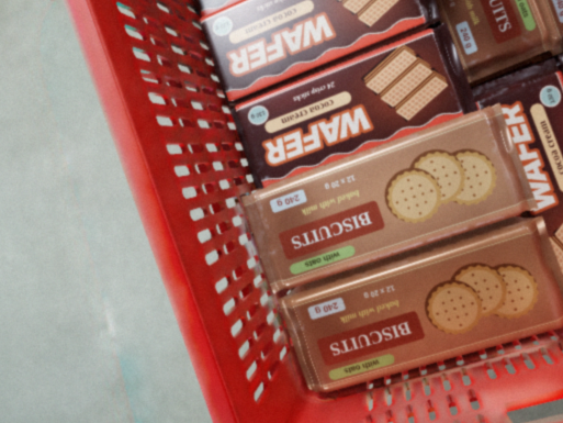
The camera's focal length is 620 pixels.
Query: Which of these two is further from the camera: the biscuit pack at pixel <334, 203>, the surface at <522, 403>? Reply in plain English.
Result: Comparing how far the biscuit pack at pixel <334, 203> and the surface at <522, 403> are from the camera, the farther is the biscuit pack at pixel <334, 203>.
Query: Assess if the surface at <527, 267> is at a larger distance from the camera than the surface at <216, 382>.
Result: yes
Query: please estimate depth for the surface at <327, 318>
Reply in plain English.
Result: The surface at <327, 318> sits 50.3 cm from the camera.
Query: If I'm looking through this camera, how far away is the surface at <471, 108>? Reply in plain English.
Result: From the viewpoint of this photo, the surface at <471, 108> is 55.2 cm away.
Query: what depth is the surface at <528, 330> at
Reply in plain English.
Result: The estimated depth of the surface at <528, 330> from the camera is 47.9 cm.
